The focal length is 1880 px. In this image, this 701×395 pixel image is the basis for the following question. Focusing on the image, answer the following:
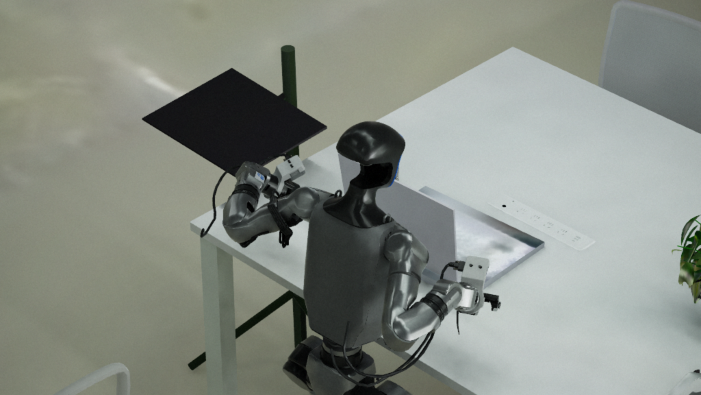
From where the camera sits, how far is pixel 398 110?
16.338 feet

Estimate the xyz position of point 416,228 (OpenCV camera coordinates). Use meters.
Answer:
(0.150, 0.071, 4.276)

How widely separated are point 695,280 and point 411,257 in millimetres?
621

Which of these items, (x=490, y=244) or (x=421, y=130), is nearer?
(x=490, y=244)

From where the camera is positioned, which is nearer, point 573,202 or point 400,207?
point 400,207

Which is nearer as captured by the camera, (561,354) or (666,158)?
(561,354)

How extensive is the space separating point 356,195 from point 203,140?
80.6 centimetres

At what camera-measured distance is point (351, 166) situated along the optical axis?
4313 millimetres

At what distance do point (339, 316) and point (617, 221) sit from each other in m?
0.899

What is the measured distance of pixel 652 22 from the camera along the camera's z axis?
515.7cm

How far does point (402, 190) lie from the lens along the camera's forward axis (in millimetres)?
4218

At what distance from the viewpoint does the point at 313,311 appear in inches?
159.21

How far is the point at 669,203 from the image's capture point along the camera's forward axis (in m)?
4.619

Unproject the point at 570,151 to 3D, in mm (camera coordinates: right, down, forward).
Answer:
(563, -116, 4814)

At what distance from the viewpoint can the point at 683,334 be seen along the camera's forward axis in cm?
418.2

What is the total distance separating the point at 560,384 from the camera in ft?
13.245

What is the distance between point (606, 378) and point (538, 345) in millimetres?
179
